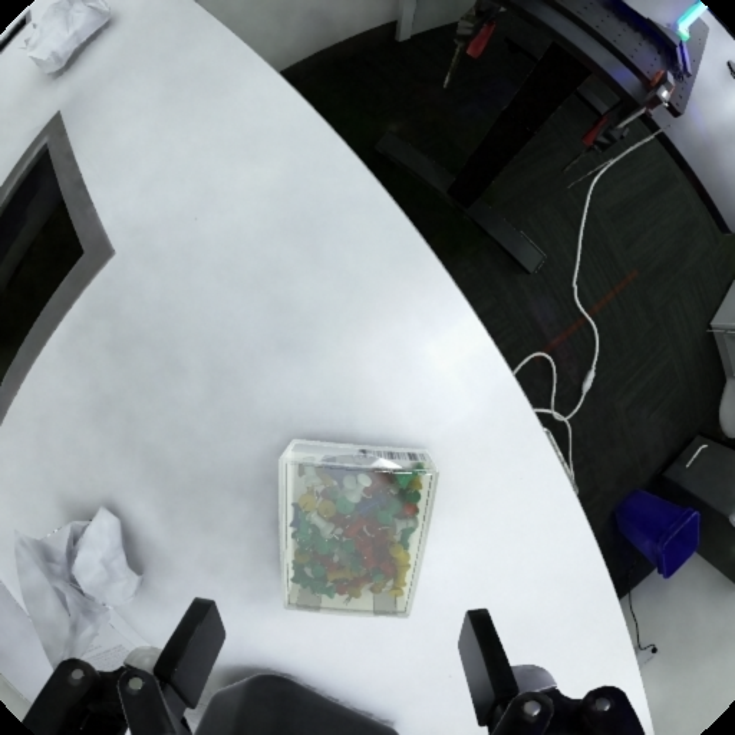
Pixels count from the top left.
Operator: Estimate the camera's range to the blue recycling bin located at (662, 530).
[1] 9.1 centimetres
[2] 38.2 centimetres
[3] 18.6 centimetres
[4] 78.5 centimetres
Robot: 4
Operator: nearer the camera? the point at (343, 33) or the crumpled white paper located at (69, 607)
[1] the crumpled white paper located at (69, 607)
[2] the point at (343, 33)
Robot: 1
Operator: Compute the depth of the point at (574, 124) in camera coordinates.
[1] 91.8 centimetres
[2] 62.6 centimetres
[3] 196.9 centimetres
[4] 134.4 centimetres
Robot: 1
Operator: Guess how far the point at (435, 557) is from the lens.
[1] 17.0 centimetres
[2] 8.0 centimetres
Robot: 1
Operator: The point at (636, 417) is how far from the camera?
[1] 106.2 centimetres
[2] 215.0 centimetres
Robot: 1
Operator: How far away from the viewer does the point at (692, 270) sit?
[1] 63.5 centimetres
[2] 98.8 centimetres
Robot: 2
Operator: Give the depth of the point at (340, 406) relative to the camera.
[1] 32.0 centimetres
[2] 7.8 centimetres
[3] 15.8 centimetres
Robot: 3
